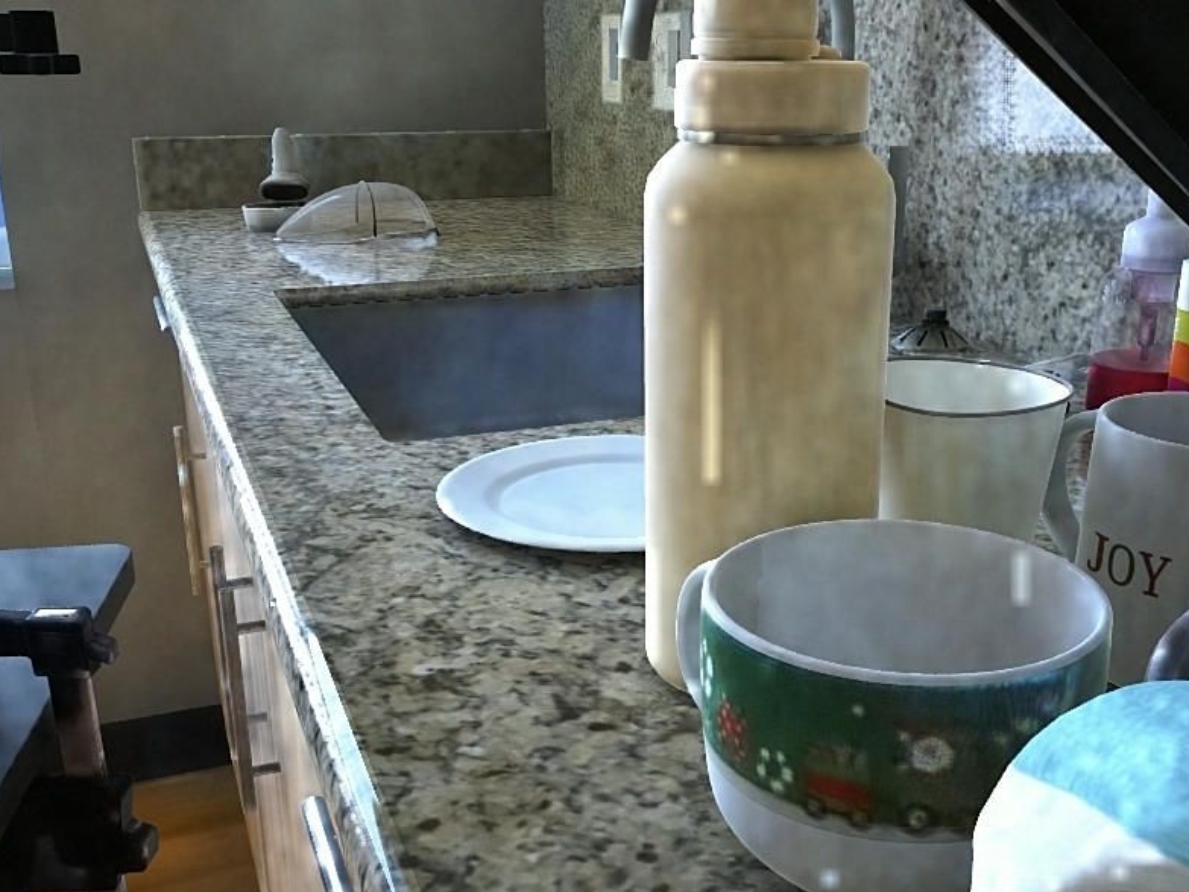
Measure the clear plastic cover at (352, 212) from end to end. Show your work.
Physical size ≈ 16.4 cm
Edges: (287, 220), (424, 205)
Size in the image = √((424 − 287)² + (220 − 205)²) = 138 px
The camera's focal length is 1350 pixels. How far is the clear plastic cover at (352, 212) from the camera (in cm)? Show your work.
Distance from the camera = focal length × physical size / size in the image = 1350 × 16.4 / 138 = 160.4 cm
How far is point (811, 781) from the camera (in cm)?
36.0
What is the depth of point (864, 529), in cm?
45.1
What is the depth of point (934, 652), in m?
0.461
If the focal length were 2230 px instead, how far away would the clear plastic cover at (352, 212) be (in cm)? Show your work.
Distance from the camera = focal length × physical size / size in the image = 2230 × 16.4 / 138 = 265.0 cm
